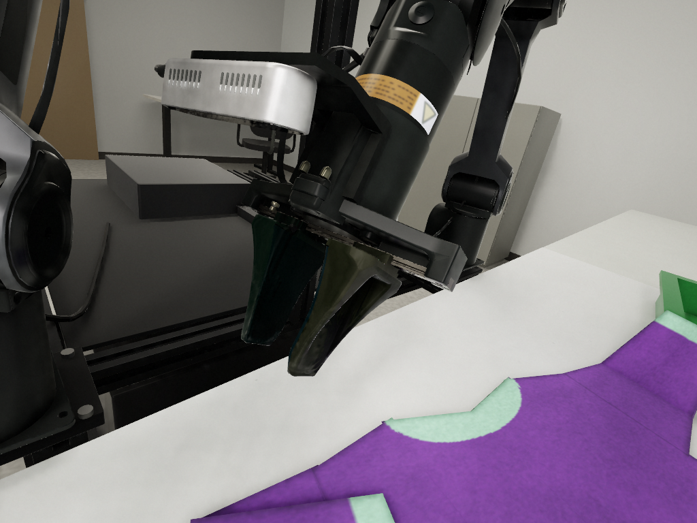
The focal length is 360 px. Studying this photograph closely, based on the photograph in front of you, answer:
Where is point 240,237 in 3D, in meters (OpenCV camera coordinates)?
(-0.208, -0.046, 0.695)

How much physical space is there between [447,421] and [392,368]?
74 mm

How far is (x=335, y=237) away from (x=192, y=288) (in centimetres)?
36.3

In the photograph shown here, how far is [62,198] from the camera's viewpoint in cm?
19.9

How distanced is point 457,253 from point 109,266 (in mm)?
521

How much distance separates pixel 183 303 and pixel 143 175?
397 millimetres

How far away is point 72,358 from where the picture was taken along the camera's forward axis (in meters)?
0.297

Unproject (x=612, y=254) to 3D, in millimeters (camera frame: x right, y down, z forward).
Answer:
(676, -18, 924)

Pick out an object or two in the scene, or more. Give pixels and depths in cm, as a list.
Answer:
- wires [51,317]: 34.3 cm

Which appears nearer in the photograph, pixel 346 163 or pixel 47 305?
pixel 346 163

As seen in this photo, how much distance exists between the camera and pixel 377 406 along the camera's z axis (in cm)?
30.5

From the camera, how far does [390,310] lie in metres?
1.993

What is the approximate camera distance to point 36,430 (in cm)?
21.5

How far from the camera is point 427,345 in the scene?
0.401m

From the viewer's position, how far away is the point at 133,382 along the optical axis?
0.374 m

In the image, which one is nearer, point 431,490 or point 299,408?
point 431,490

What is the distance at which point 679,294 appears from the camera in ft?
1.761

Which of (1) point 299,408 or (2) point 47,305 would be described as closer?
(1) point 299,408
